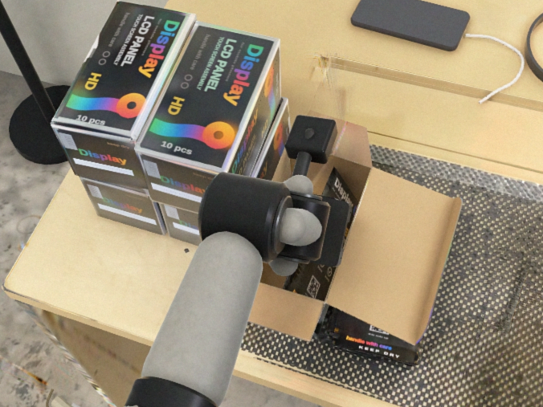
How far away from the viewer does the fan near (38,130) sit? About 77.0 inches from the camera.
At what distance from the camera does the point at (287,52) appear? Depth: 40.9 inches.
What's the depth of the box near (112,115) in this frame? Somewhere near 29.0 inches.
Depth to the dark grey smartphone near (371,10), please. 41.6 inches, roughly.
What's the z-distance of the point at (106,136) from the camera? It's 28.6 inches away.
